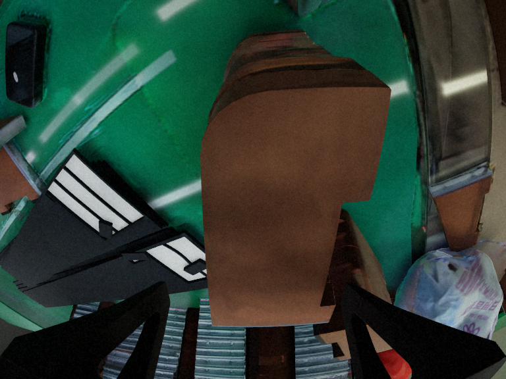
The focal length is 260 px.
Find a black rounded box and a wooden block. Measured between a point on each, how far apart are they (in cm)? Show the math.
Black rounded box: pixel (24, 42), depth ≈ 12.1 cm
Wooden block: pixel (321, 133), depth ≈ 6.1 cm
Offset across the image ≈ 22.1 cm
Depth offset = 12.1 − 6.1 = 6.0 cm
Total distance = √(offset across the image² + depth offset²) = √(22.1² + 6.0²) = 22.9 cm
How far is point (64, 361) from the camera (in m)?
0.039
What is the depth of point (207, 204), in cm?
7.9
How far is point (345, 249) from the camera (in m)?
0.216
